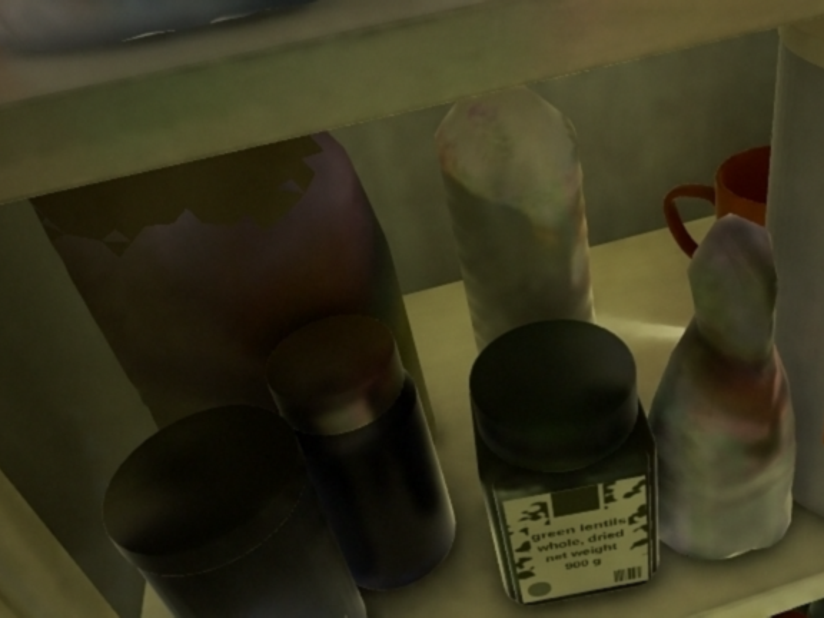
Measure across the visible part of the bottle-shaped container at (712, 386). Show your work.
Physical size: about 5.8 cm
Endpoints: (655, 392), (788, 380)
Size in pixels = sqrt((788 - 655)^2 + (392 - 380)^2) = 134 px
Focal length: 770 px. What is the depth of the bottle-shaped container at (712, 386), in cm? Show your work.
Distance from the camera = focal length * physical size / size in pixels = 770 * 5.8 / 134 = 33.3 cm
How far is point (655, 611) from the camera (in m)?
0.36
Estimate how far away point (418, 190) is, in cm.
54.3
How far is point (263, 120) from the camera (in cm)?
17.8
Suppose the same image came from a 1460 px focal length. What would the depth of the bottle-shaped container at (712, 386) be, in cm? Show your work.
Distance from the camera = focal length * physical size / size in pixels = 1460 * 5.8 / 134 = 63.2 cm
